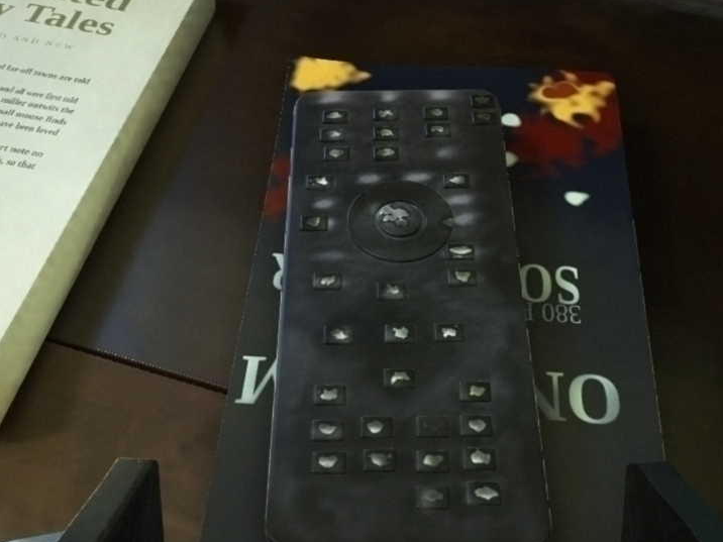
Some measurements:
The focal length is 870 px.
Q: distance between the remote control @ (x=351, y=456) and point (x=327, y=541) (inches)?
About 0.7 in, straight-line.
For my depth test, please say which of point (x=441, y=520) and point (x=395, y=157) is the farther object.
Point (x=395, y=157) is more distant.
Estimate how far from the lens point (x=711, y=14) is. I need it in inches.
It's about 14.0 in away.
How far is point (x=406, y=121) away from point (x=277, y=419) (inches)?
3.8 in
how far away is point (x=395, y=157) from point (x=711, y=14)
I need it in inches.
Around 7.6 in.
